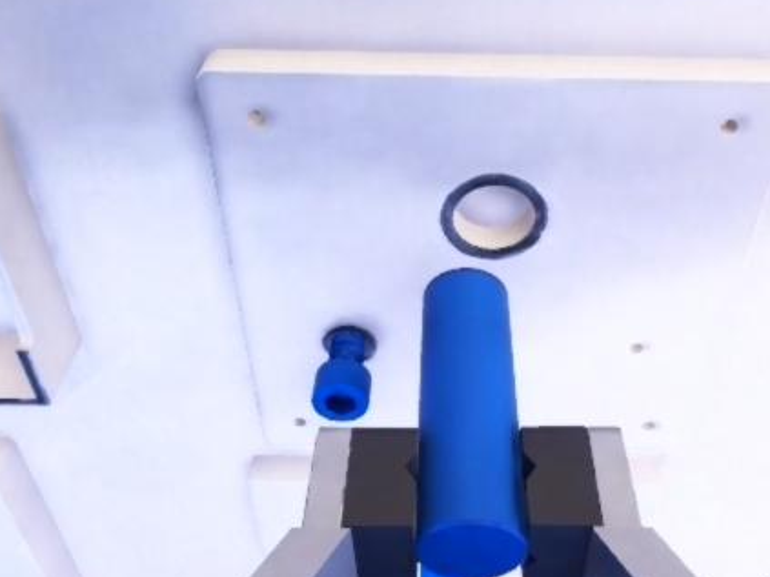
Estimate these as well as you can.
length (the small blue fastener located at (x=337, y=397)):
21 mm
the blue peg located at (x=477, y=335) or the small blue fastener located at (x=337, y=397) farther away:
the small blue fastener
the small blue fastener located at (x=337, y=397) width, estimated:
12 mm
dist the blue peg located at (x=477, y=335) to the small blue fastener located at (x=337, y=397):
62 mm
